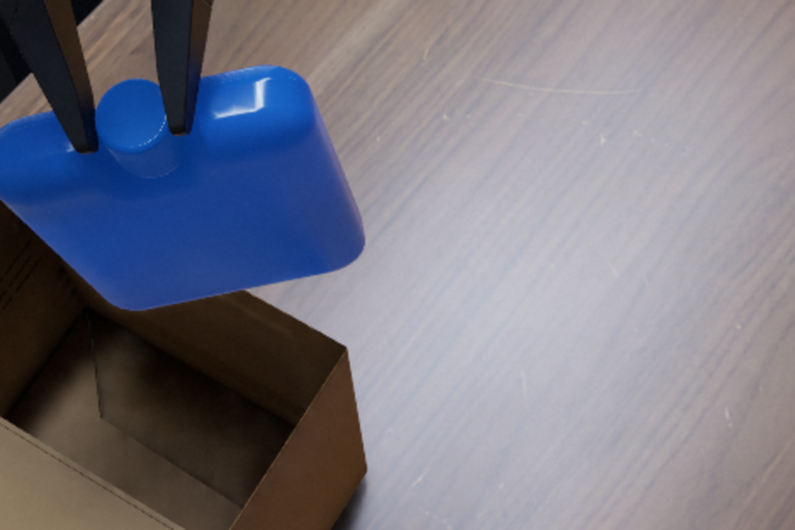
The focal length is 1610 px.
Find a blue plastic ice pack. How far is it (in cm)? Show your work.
Pixel: (255, 128)
Edges: (20, 218), (336, 154)
Span in the image = sqrt((336 - 20)^2 + (218 - 154)^2) = 322 px
Actual span ≈ 8.9 cm
Depth = focal length * actual span / span in the image = 1610 * 8.9 / 322 = 44.5 cm
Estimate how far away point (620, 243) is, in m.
0.731
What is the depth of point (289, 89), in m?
0.417
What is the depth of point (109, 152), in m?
0.429
